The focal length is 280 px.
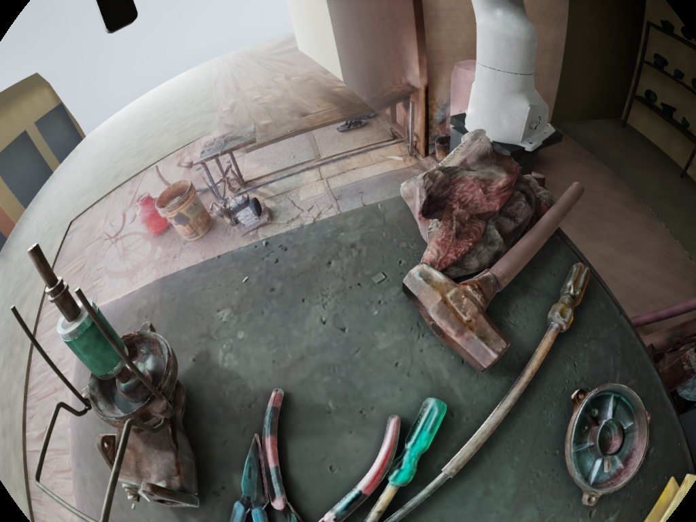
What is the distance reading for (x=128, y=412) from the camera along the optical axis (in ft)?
0.61

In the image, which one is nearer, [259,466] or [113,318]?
[259,466]

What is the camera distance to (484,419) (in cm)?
21.3

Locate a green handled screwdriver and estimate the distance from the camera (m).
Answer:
[406, 468], 0.183 m

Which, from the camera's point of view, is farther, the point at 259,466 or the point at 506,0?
the point at 506,0

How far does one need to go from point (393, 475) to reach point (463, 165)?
0.34 metres

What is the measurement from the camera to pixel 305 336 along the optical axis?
29.5 cm

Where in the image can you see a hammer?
(461, 308)

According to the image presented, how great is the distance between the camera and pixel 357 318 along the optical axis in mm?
300

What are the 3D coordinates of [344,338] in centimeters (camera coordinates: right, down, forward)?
(-0.3, 8.1, 28.8)

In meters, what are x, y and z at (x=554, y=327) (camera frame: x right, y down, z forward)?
(0.211, 0.068, 0.231)

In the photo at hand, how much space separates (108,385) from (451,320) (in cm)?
35.9

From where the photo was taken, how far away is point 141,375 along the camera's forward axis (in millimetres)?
168

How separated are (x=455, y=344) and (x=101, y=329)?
289mm

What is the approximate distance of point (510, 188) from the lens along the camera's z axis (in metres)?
0.28

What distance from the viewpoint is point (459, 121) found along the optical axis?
19.90 inches

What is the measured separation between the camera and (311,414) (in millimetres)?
243

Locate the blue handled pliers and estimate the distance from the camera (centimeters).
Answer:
[255,499], 18.5 centimeters

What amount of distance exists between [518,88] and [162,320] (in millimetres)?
672

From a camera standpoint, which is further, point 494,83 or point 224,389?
point 494,83

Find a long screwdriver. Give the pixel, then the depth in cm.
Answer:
[557, 316], 23.2 cm

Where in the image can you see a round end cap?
(622, 410)
